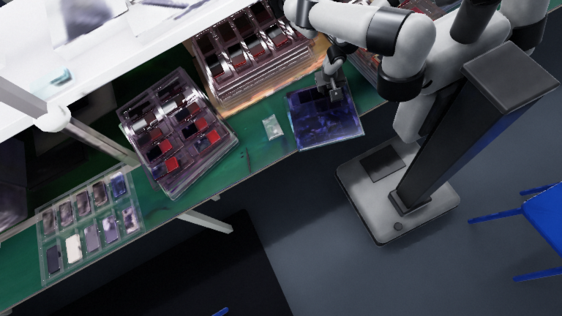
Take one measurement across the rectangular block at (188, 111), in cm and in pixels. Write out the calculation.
Physical size ~ 10.4 cm
Edge pixels: (176, 120), (198, 105)
Size in the image = sqrt((198 - 176)**2 + (120 - 105)**2) = 27 px
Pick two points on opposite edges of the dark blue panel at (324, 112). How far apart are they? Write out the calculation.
Physical size ~ 24.7 cm
Edge pixels: (291, 121), (354, 105)
Size in the image = sqrt((354 - 291)**2 + (121 - 105)**2) = 65 px
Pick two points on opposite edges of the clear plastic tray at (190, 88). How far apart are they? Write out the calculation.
Physical size ~ 33.7 cm
Edge pixels: (135, 151), (206, 102)
Size in the image = sqrt((206 - 135)**2 + (151 - 102)**2) = 86 px
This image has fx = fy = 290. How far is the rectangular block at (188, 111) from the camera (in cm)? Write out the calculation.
Distance = focal length * physical size / size in the image = 290 * 10.4 / 27 = 111.7 cm
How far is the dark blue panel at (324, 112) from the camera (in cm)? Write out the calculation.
Distance = focal length * physical size / size in the image = 290 * 24.7 / 65 = 110.2 cm
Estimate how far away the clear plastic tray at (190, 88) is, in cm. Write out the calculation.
Distance = focal length * physical size / size in the image = 290 * 33.7 / 86 = 113.6 cm
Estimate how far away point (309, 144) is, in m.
1.079
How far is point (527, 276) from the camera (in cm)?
131.7
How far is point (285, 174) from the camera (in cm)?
187.4
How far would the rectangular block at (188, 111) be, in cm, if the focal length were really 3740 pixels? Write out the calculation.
Distance = focal length * physical size / size in the image = 3740 * 10.4 / 27 = 1440.6 cm
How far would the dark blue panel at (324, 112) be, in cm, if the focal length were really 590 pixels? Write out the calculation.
Distance = focal length * physical size / size in the image = 590 * 24.7 / 65 = 224.2 cm
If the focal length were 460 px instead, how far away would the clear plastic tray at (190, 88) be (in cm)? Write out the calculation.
Distance = focal length * physical size / size in the image = 460 * 33.7 / 86 = 180.3 cm
